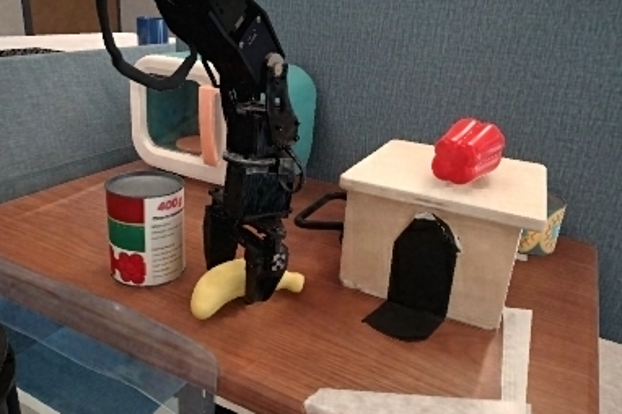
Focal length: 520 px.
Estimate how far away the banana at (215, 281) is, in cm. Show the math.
Physical size ≈ 2.8 cm
Edge pixels: (208, 270), (227, 301)
Apparent size = sqrt((227 - 208)^2 + (301 - 270)^2) = 36 px
Distance from the camera = focal length * physical size / apparent size = 520 * 2.8 / 36 = 40.4 cm
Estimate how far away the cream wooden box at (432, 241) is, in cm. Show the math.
Physical size ≈ 13.7 cm
Edge pixels: (341, 241), (519, 241)
Apparent size = 519 - 341 = 178 px
Distance from the camera = focal length * physical size / apparent size = 520 * 13.7 / 178 = 40.0 cm
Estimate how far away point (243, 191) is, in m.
0.375
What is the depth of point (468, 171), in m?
0.393
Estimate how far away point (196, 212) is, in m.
0.585
